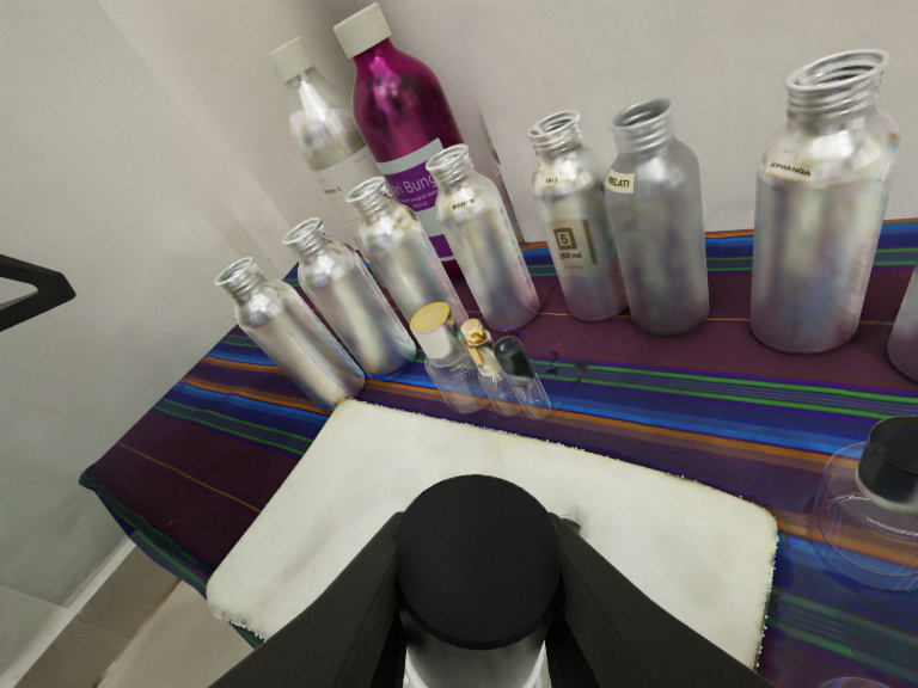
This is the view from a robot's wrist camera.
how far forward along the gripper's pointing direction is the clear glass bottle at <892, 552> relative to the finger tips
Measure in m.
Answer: Roughly 0.054 meters ahead of the tips.
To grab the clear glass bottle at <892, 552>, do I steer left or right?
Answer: I'm going with right.
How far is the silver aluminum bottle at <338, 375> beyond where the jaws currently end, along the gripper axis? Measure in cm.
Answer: Something like 29.8 centimeters.
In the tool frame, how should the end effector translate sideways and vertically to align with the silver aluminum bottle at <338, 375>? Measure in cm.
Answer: The gripper should go 11.3 centimeters left and 9.2 centimeters down.
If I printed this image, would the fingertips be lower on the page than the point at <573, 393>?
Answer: Yes.
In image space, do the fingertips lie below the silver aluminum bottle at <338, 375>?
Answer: Yes.
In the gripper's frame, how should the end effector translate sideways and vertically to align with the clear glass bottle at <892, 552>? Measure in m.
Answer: You'd move 0.153 meters right and 0.057 meters down.
